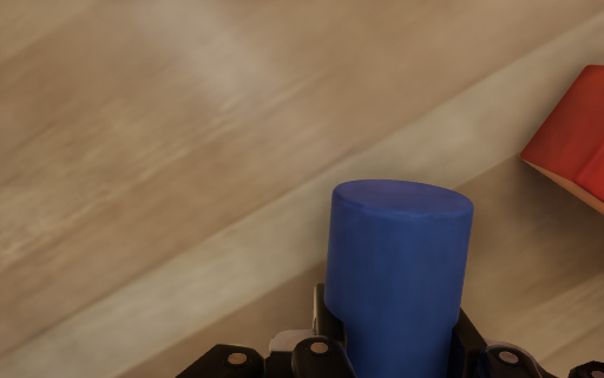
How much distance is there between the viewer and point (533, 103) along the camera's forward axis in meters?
0.165

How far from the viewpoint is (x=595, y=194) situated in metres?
0.135

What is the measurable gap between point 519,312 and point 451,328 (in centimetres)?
5.7

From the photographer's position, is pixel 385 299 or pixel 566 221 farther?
pixel 566 221

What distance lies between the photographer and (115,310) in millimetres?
180

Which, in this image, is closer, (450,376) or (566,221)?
(450,376)

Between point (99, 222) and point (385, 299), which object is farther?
point (99, 222)

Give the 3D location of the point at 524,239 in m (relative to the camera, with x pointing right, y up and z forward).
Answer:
(0.074, -0.017, 0.176)

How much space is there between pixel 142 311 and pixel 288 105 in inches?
3.37

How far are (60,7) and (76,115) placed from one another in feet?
0.103

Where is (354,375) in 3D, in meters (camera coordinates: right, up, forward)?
(0.011, -0.039, 0.110)

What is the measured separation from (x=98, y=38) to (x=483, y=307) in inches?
5.97

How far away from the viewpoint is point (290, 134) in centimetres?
16.6

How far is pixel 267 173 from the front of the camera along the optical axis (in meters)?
0.169

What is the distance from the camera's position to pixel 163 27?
0.516ft

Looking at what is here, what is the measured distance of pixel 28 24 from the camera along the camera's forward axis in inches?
6.16

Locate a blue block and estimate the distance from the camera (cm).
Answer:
[386, 267], 12.9 cm

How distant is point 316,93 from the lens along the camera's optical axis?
163mm
